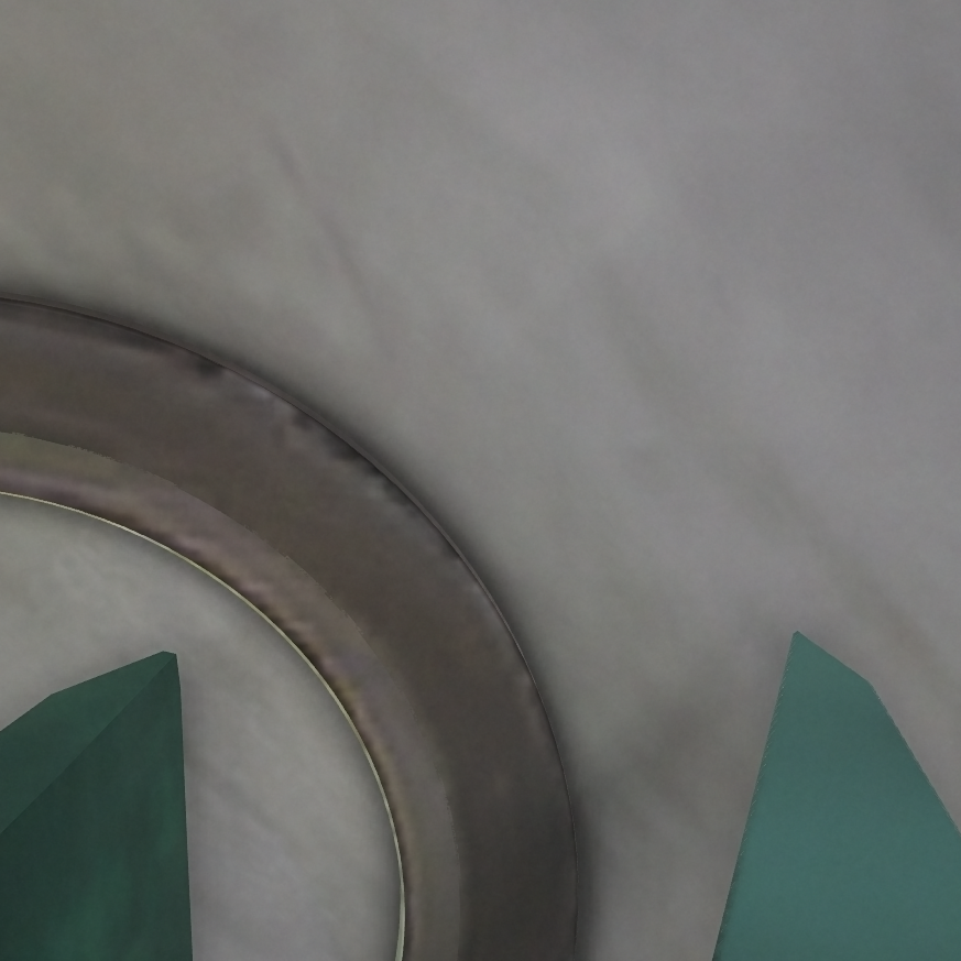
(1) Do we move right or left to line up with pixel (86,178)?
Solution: left
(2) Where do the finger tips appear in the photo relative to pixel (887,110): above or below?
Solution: below
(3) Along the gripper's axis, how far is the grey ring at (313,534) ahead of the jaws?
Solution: 1.8 cm
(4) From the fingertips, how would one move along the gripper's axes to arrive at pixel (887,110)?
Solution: 3.4 cm to the right; 5.1 cm up; 2.4 cm forward
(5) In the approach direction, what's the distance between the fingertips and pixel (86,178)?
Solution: 2.0 cm
